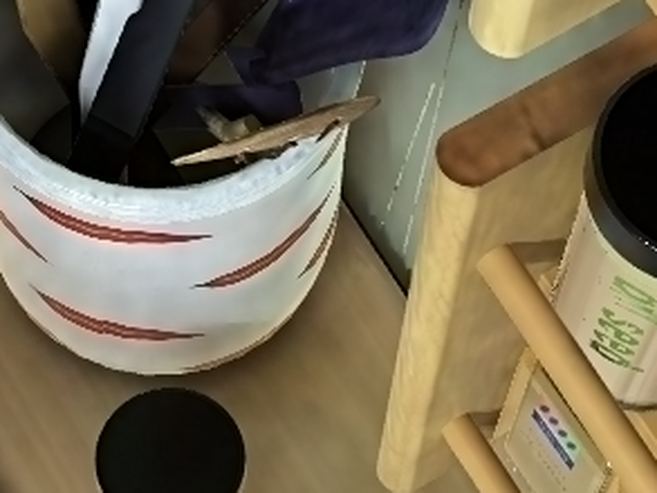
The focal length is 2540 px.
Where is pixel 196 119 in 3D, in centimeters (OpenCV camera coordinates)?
(-4.7, -4.5, 89.9)

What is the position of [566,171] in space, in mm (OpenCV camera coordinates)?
(54, -17, 572)

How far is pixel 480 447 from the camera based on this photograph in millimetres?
708

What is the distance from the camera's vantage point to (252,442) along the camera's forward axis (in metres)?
0.963

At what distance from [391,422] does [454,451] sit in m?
0.020

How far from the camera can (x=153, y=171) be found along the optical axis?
903 millimetres

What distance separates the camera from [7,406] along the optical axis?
3.162 feet

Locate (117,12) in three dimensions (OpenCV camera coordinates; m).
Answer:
(-0.069, -0.077, 0.834)

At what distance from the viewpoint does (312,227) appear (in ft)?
2.955

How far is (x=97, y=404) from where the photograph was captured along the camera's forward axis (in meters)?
0.966

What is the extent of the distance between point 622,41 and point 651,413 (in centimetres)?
10.6

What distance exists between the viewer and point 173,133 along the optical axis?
1.002 metres

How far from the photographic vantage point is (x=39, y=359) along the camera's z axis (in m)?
0.971

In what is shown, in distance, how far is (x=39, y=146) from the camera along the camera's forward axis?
39.24 inches
